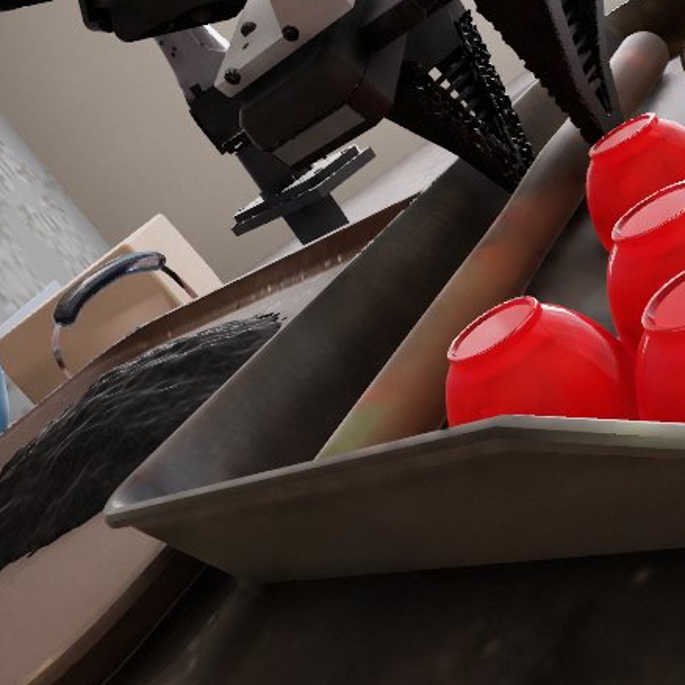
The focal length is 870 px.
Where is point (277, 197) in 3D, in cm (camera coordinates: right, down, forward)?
(-6.7, -15.1, 90.7)

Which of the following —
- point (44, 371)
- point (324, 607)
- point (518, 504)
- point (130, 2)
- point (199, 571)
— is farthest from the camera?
point (44, 371)

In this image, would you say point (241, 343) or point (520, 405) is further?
point (241, 343)

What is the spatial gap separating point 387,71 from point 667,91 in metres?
0.194

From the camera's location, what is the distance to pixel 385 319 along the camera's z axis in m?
0.267

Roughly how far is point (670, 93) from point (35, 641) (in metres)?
0.308

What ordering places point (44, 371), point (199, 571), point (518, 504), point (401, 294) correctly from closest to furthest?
point (518, 504)
point (199, 571)
point (401, 294)
point (44, 371)

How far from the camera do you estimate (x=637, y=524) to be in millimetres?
124

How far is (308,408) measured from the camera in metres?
0.241

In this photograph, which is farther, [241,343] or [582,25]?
[241,343]

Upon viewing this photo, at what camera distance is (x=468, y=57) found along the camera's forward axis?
30.5 centimetres

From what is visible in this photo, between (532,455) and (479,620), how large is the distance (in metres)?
0.048

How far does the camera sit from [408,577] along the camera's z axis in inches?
6.95

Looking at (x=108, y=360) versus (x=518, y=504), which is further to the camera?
(x=108, y=360)

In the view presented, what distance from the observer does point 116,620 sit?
0.209 meters

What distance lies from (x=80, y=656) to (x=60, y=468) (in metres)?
0.190

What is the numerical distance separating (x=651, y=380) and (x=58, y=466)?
1.016ft

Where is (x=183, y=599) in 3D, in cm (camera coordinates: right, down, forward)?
(-4.0, 6.6, 23.6)

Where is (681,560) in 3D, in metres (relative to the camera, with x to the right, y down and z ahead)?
(0.051, 0.033, 0.132)

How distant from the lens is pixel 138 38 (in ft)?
1.313

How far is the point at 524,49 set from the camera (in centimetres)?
25.0

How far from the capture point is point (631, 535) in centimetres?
12.8

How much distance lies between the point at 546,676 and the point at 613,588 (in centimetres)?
1.7
